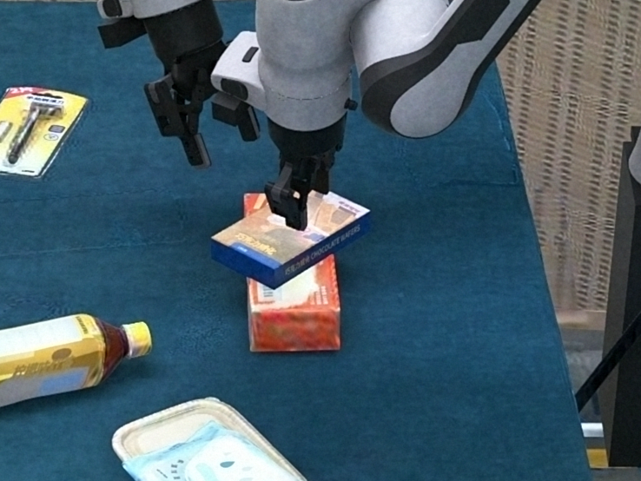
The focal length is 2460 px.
The distance from the camera to the razor seen at <16, 135> is 2.84 m.
The depth at the orange red long box seen at <278, 326> is 2.47 m.
The 3D distance between the razor seen at <16, 135> and pixel <217, 421> comes to 0.66 m.
